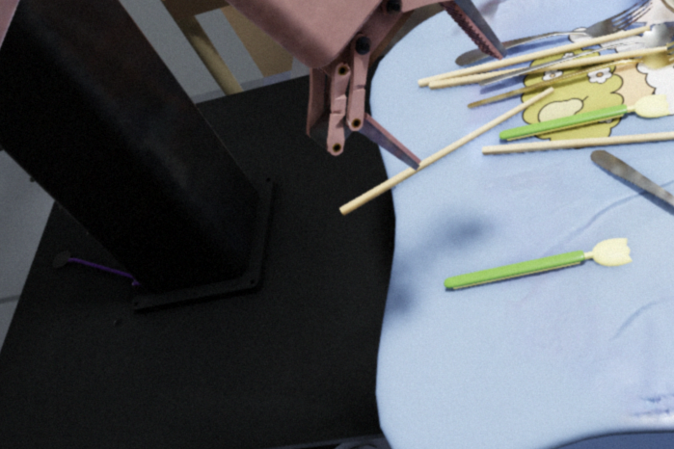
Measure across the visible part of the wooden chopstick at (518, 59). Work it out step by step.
Physical span: about 21.5 cm
Opposite edges: (418, 83), (649, 28)
Span in pixels = sqrt((649 - 418)^2 + (83 - 28)^2) = 237 px
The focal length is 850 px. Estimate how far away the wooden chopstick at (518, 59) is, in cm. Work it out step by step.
Distance = focal length * physical span / span in pixels = 850 * 21.5 / 237 = 77.1 cm
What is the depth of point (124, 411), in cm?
95.7
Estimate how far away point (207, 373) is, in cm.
95.2
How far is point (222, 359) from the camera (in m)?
0.96
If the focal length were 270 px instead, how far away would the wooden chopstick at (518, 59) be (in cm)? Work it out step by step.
Distance = focal length * physical span / span in pixels = 270 * 21.5 / 237 = 24.5 cm
